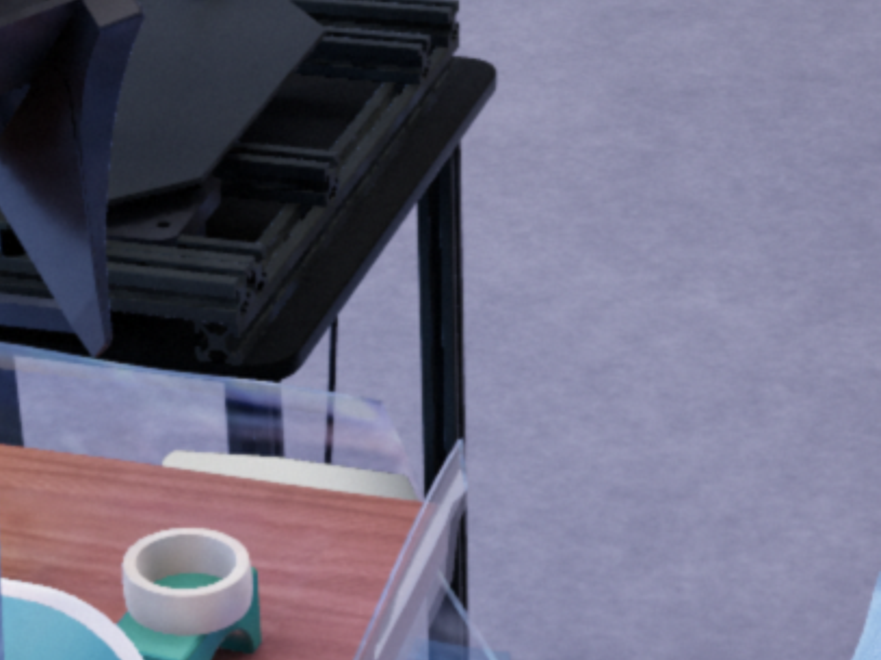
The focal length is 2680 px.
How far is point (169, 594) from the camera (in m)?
0.851
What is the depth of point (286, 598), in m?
0.931
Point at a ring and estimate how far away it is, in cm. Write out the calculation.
Pixel: (180, 555)
Edge pixels: (123, 582), (252, 582)
Apparent size = 252 − 123 = 129 px
True size ≈ 4.1 cm
Depth = focal length × true size ÷ apparent size = 2680 × 4.1 ÷ 129 = 85.2 cm
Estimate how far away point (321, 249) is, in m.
1.231
